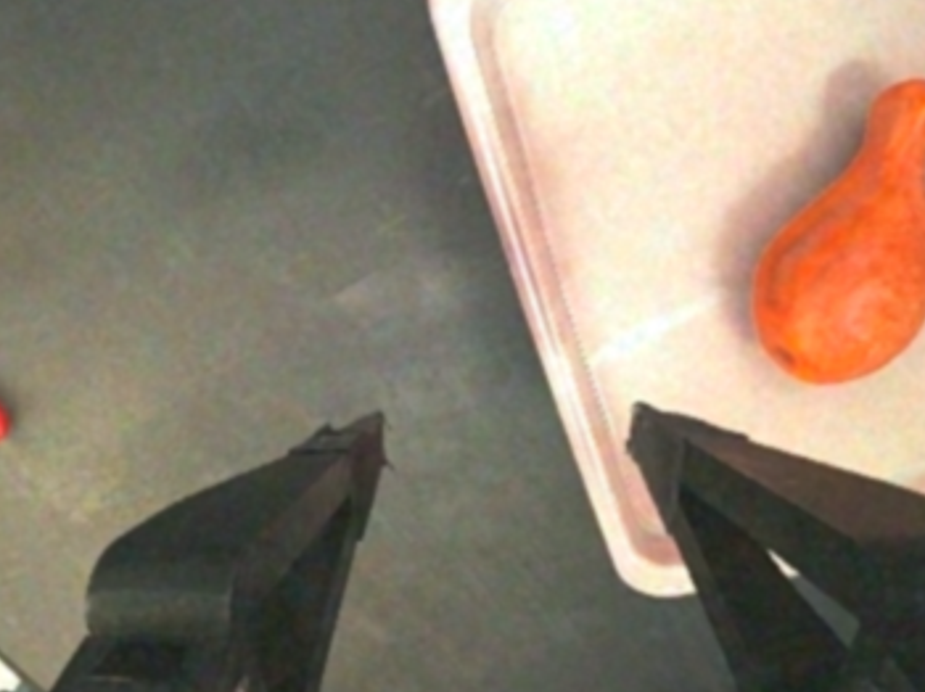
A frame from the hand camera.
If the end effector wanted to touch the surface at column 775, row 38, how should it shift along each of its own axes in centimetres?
The surface at column 775, row 38 is 7.2 cm to the right, 8.2 cm up and 6.3 cm forward.
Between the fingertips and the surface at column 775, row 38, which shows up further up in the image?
The surface at column 775, row 38 is further up in the image.
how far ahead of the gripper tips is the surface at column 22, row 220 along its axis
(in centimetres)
About 16.7 cm, forward only.
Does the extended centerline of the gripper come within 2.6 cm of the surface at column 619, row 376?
No
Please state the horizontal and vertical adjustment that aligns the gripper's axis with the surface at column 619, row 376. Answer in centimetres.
In the tool frame, pointing the fingers straight at the surface at column 619, row 376 calls for a shift of 4.2 cm to the right and 1.6 cm down.
